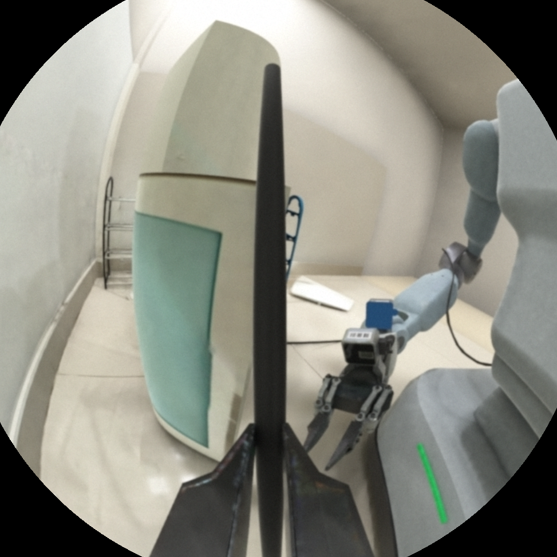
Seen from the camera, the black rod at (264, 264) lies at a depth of 6.3 cm.
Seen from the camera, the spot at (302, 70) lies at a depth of 103.8 cm.
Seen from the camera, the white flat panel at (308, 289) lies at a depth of 141.5 cm.
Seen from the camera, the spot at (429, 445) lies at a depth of 21.2 cm.
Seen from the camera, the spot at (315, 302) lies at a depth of 124.5 cm.
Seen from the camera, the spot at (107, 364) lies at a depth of 46.1 cm.
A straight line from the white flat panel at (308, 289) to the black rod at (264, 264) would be 137.0 cm long.
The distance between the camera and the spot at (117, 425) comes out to 31.3 cm.
